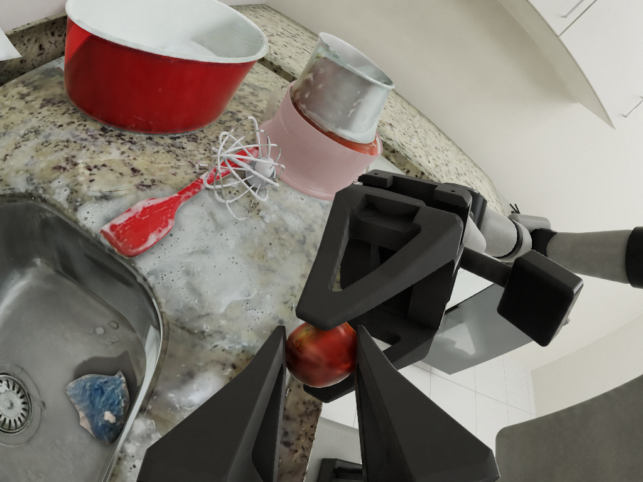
### Seen from the camera, which is farther off, the surface at (115, 123) or the big red mixing bowl at (120, 65)?
The surface at (115, 123) is deeper.

### What's the camera depth reading for the red spatula at (137, 235), in inches?
Around 10.5 inches.

### Depth reading at the surface at (562, 205), in inches?
It's roughly 51.1 inches from the lens.

### Please report the distance between the lens and the silver metal container at (335, 103). [inches]
15.8 inches.

### Give me the depth of the wire whisk at (262, 169). [inches]
15.4 inches, roughly.

### How far into the scene is the surface at (443, 98), counting from the camera, in inches?
It's roughly 44.7 inches from the lens.

